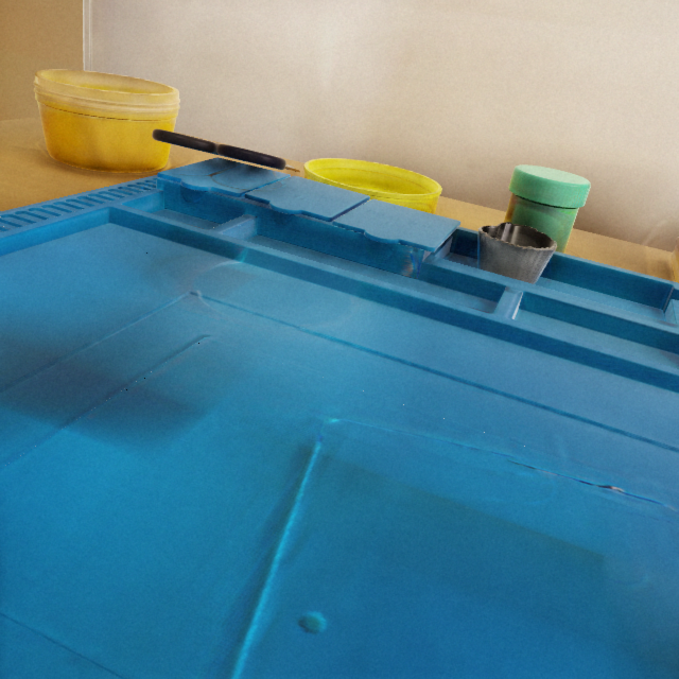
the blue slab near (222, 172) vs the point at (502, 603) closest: point at (502, 603)
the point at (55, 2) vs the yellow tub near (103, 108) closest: yellow tub near (103, 108)
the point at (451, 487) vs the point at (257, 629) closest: point at (257, 629)
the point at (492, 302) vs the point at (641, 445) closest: point at (641, 445)
